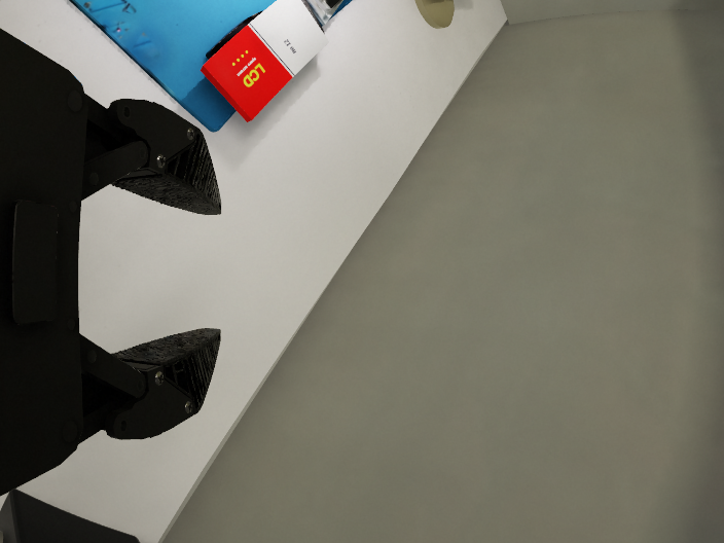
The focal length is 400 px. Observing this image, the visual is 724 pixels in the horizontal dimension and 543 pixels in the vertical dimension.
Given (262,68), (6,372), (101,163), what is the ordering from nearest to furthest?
(6,372), (101,163), (262,68)

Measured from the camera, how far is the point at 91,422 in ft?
0.286

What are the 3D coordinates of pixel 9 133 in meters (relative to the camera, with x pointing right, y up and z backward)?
(-0.060, 0.023, -0.046)

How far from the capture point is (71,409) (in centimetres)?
6.2

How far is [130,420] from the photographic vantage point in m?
0.100

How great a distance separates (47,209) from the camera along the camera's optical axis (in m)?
0.056

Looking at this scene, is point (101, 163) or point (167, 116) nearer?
point (101, 163)

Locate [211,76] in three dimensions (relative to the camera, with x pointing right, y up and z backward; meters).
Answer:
(-0.157, 0.203, -0.362)

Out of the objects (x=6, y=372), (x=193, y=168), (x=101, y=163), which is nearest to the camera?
(x=6, y=372)

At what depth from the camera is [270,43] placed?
0.405 meters

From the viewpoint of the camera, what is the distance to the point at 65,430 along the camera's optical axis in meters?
0.059

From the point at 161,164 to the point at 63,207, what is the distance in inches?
2.41

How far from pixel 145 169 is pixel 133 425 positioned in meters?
0.081

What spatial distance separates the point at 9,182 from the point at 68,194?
1.6 centimetres

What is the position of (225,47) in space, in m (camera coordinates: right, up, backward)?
(-0.145, 0.239, -0.364)

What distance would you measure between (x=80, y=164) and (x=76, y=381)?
45mm

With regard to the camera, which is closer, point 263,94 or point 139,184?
point 139,184

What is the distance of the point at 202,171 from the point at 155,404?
0.093 m

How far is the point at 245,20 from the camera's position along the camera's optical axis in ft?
1.296

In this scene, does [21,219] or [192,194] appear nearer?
[21,219]

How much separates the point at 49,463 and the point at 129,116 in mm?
95

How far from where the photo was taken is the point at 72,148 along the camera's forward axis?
0.207 feet

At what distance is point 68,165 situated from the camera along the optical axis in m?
0.063
